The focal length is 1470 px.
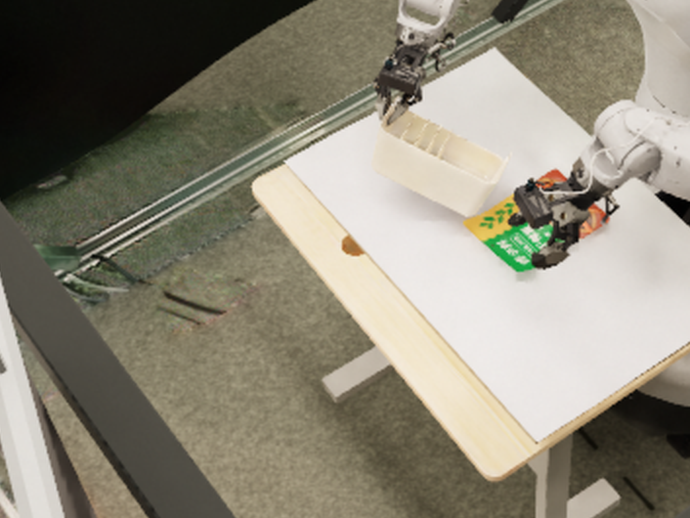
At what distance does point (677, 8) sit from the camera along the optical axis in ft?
7.369

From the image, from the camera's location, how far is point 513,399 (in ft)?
8.147

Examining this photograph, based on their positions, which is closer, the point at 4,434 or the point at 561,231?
the point at 4,434

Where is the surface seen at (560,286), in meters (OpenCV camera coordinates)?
(0.385, 0.049, 2.620)

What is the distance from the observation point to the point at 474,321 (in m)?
2.590

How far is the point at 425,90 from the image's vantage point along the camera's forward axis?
2943 millimetres

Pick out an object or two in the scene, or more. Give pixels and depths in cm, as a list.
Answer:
- cream bin (397, 145): 260.0 cm

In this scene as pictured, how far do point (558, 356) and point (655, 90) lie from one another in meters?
0.491

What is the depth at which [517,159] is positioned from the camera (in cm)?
281.3

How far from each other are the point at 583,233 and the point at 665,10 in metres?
0.535

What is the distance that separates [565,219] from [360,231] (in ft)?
1.771

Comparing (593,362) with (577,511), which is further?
(577,511)

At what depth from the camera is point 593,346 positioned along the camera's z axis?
8.315 feet

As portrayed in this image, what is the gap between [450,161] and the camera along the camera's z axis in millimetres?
2739

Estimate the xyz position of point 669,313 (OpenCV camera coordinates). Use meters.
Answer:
(0.570, 0.096, 2.562)

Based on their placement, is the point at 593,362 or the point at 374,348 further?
the point at 374,348

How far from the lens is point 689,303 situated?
2571mm

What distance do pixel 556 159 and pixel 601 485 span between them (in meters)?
0.737
